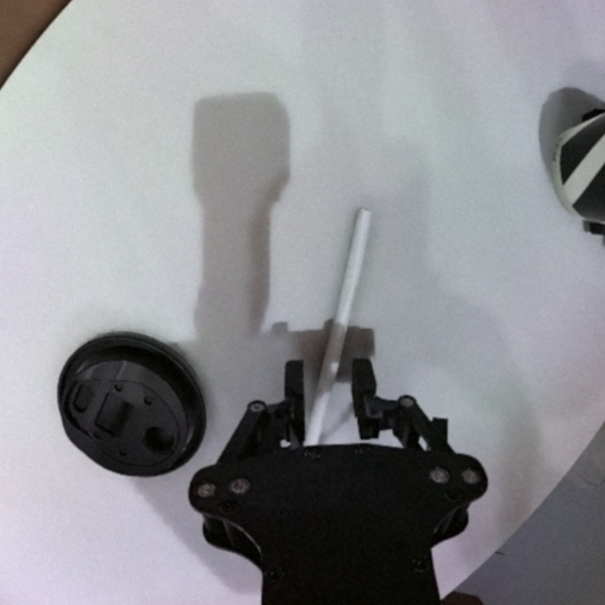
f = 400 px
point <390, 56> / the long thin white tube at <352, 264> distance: 12.1 centimetres
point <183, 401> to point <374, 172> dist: 15.6 centimetres
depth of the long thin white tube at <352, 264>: 20.2 centimetres
